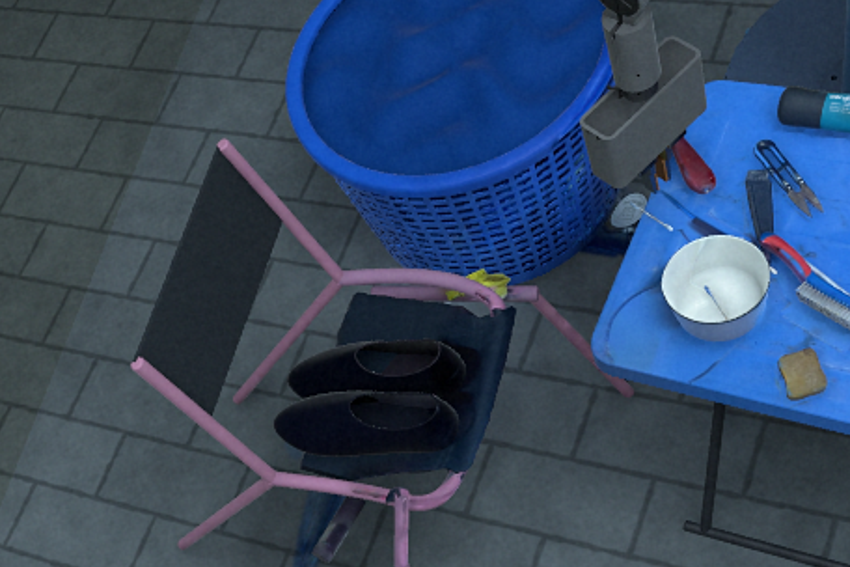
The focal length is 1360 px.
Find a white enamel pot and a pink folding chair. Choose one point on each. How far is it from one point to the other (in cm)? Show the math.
White enamel pot: at (735, 288), depth: about 151.6 cm
Pink folding chair: at (172, 336), depth: about 163.1 cm
Difference across the image: about 64.1 cm
Depth difference = 163.1 - 151.6 = 11.5 cm
Total distance = sqrt(difference across the image^2 + depth difference^2) = sqrt(64.1^2 + 11.5^2) = 65.1 cm
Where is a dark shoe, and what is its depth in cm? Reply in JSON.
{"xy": [310, 422], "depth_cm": 178.5}
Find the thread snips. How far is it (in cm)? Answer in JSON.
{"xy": [791, 193], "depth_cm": 154.7}
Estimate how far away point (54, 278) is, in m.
2.58
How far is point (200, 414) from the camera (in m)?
1.67
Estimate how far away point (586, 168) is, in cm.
205.2
